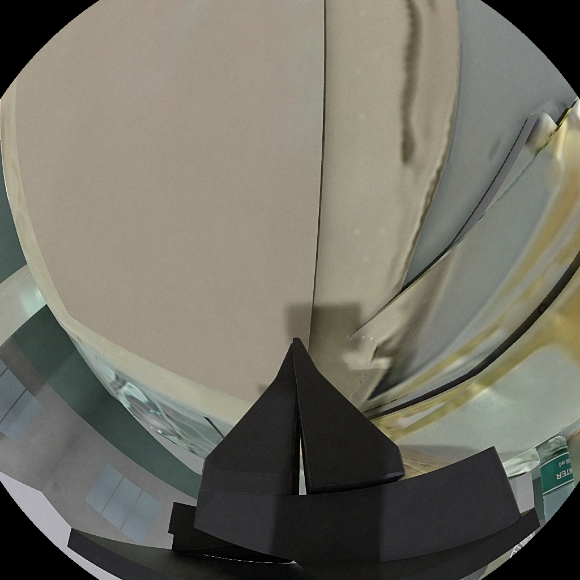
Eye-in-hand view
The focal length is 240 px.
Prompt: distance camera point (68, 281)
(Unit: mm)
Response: 223 mm

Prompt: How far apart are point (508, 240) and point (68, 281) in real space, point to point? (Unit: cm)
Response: 43.0 cm

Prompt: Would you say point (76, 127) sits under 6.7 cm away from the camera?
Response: nope

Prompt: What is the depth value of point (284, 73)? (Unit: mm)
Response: 68 mm

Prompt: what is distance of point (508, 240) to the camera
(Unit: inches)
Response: 3.2 in

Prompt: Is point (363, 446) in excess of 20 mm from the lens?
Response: yep

